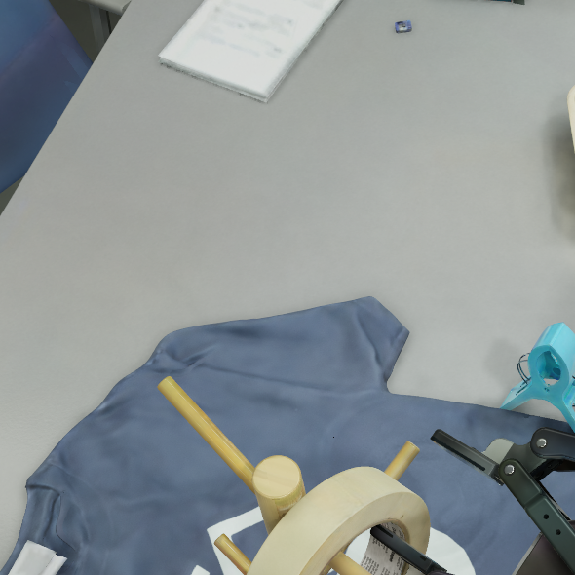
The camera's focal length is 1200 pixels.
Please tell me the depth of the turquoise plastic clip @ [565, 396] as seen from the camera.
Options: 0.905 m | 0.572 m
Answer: 0.905 m
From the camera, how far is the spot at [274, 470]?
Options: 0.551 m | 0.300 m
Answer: 0.551 m
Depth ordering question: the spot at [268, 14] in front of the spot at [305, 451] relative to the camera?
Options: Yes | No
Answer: No
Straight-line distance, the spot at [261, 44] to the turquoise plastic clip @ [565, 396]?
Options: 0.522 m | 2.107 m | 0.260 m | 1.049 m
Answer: 0.522 m
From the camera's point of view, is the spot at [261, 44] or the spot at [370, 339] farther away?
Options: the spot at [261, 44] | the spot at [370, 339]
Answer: the spot at [261, 44]
